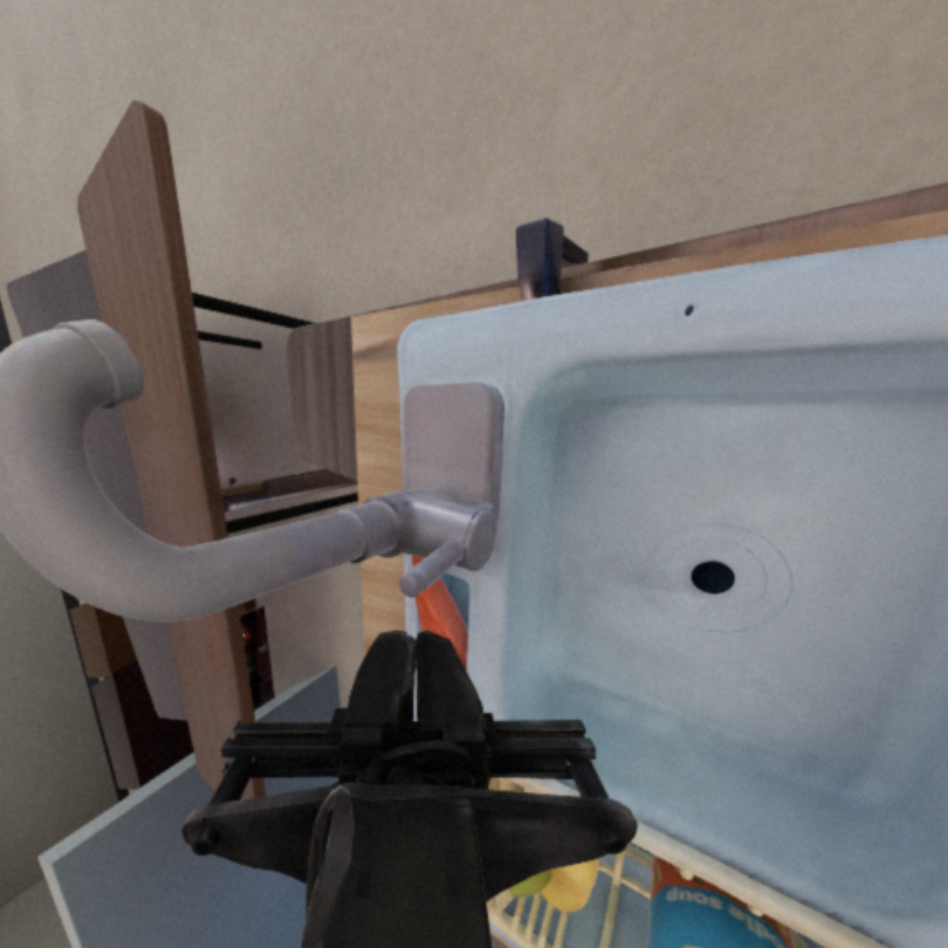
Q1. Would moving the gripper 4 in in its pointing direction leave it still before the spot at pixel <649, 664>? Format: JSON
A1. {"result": false}

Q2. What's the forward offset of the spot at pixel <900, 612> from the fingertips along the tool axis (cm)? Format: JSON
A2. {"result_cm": 1.8}

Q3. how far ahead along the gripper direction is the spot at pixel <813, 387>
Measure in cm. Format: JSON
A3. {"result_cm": 3.2}

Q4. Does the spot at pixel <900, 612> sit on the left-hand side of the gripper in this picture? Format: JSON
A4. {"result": false}

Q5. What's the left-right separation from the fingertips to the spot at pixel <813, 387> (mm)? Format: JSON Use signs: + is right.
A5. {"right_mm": 157}

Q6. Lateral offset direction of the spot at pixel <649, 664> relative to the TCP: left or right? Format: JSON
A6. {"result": "right"}

